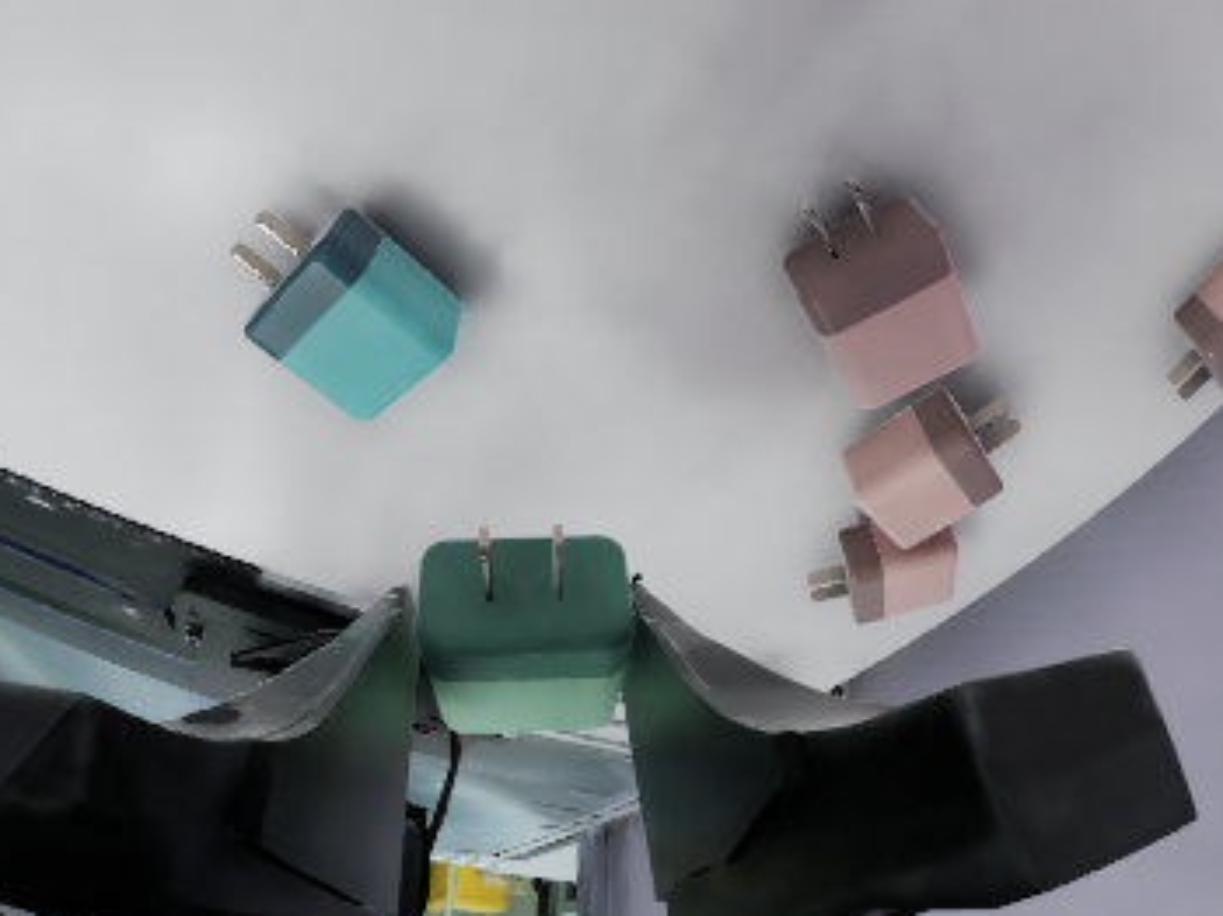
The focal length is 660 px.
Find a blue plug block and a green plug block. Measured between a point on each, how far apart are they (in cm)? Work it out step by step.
Blue plug block: at (365, 361), depth: about 16.4 cm
Green plug block: at (494, 620), depth: about 11.9 cm
Gap in the image plane: about 6.9 cm
Depth gap = 16.4 - 11.9 = 4.5 cm
Straight-line distance = sqrt(gap in the image plane^2 + depth gap^2) = sqrt(6.9^2 + 4.5^2) = 8.2 cm
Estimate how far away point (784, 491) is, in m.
0.232
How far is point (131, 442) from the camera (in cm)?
22.6
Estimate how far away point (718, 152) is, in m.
0.142
